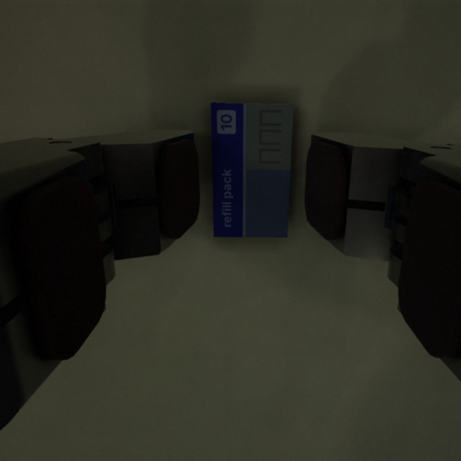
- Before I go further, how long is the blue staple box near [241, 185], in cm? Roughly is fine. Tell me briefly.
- 5 centimetres.
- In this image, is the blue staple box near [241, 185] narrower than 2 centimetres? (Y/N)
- N.
